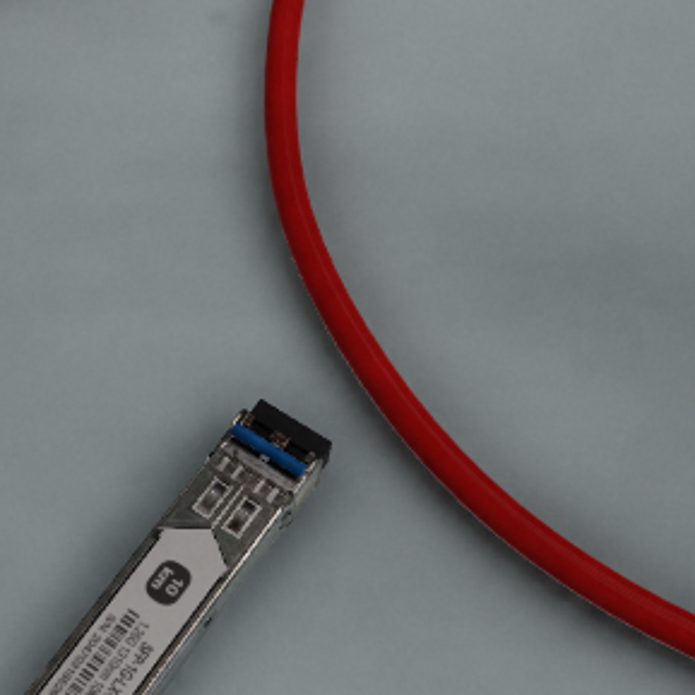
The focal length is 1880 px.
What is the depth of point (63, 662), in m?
0.25
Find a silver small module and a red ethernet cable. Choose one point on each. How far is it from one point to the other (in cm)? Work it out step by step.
Silver small module: at (253, 508), depth ≈ 26.3 cm
Red ethernet cable: at (462, 482), depth ≈ 27.2 cm
Difference across the image ≈ 3.1 cm
Depth difference = 27.2 - 26.3 = 0.9 cm
Total distance = √(difference across the image² + depth difference²) = √(3.1² + 0.9²) = 3.2 cm
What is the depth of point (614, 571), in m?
0.27
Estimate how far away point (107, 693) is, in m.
0.25
